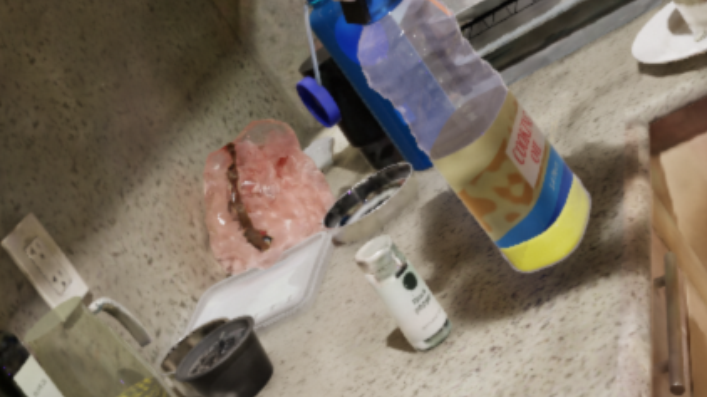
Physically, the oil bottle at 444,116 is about 249 millimetres in length.
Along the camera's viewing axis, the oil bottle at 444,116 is 919 millimetres out.
